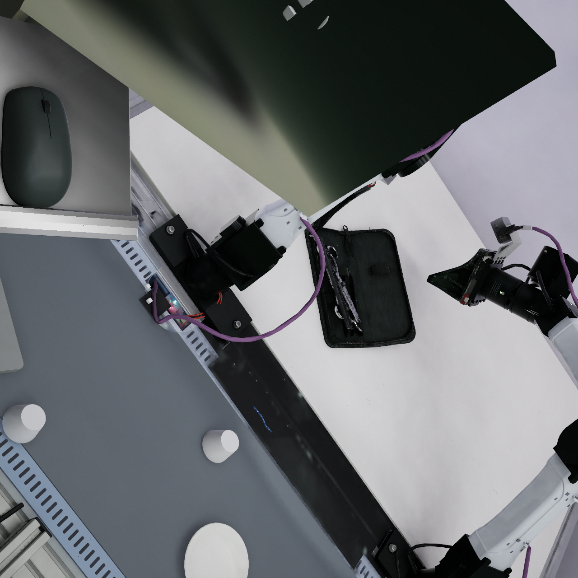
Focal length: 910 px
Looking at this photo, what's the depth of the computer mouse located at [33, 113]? Around 80 centimetres
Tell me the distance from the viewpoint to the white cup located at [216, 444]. Around 127 centimetres
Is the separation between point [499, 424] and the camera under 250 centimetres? Yes
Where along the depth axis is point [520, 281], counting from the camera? Around 156 centimetres
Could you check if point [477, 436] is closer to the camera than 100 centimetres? No
